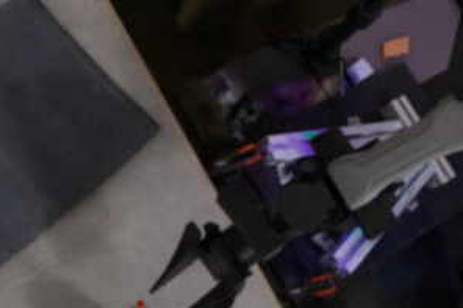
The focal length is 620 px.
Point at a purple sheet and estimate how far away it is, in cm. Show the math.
Location: (427, 52)
Edge pixels: (399, 4), (427, 79)
Span in the image = √((427 - 399)² + (79 - 4)²) = 80 px
Actual span ≈ 17.8 cm
Distance from the camera = focal length × actual span / span in the image = 620 × 17.8 / 80 = 137.9 cm
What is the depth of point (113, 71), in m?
1.04
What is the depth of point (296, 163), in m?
1.10
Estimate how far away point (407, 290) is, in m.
1.10
